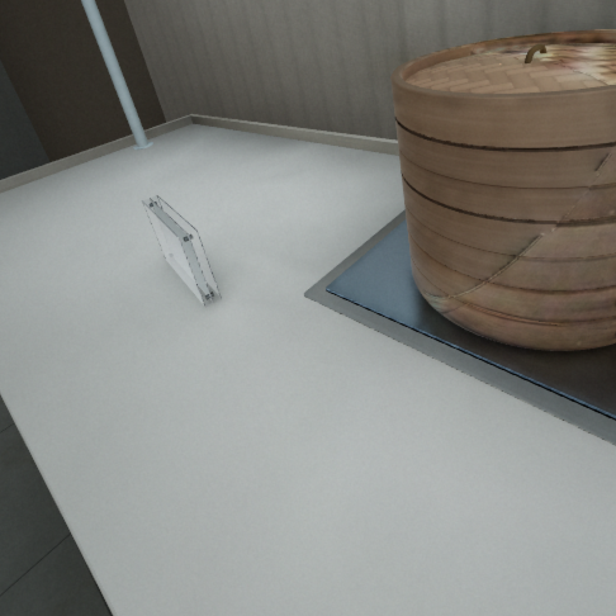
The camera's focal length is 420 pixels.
### What distance is there between the steamer basket at column 562, row 185 and the clear sign block at column 190, row 268? In m, please. Tell me briefly.
Straight line: 0.406 meters.

### What distance is there between the bamboo steamer at column 458, row 85 and point column 408, row 588? In m, please. Tell me briefly.
Straight line: 0.356 meters.

### What distance is there between point column 406, row 155 and point column 145, row 429? In m, please. Tell me briefly.
Straight line: 0.347 meters.

### What distance is there between point column 227, row 573 and point column 417, row 497? In m, please. Tell me briefly.
Straight line: 0.134 meters.

### What distance is there between point column 227, row 238 and point column 502, row 301? In m, please. Tell me briefly.
Straight line: 0.447 meters.

